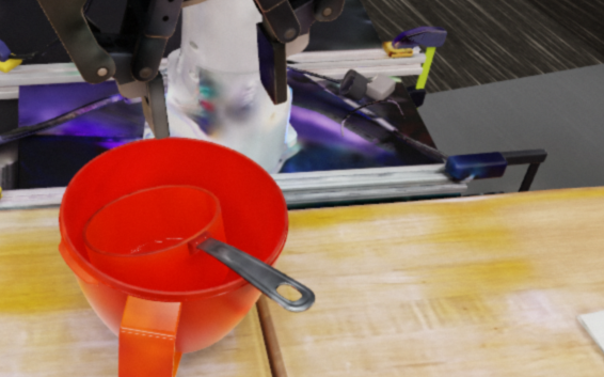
What's the distance from my viewpoint to the red measuring cup located at (x=192, y=240)? (Unit: cm)
45.2 cm.
What's nearer the camera in this picture, the surface at (x=259, y=125) or the surface at (x=67, y=207)?
The surface at (x=67, y=207).
If I'm looking through this camera, how far away is the surface at (x=236, y=237)? (Unit: cm)
53.3 cm.
Depth to the surface at (x=414, y=271), please. (Unit: cm)
56.5 cm.
The surface at (x=419, y=216): more than 30 cm from the lens or not? Return a boolean.
True
Could you work out the distance between the surface at (x=236, y=237) and the red measuring cup located at (x=192, y=240)? (Unit: cm)
8.4 cm.
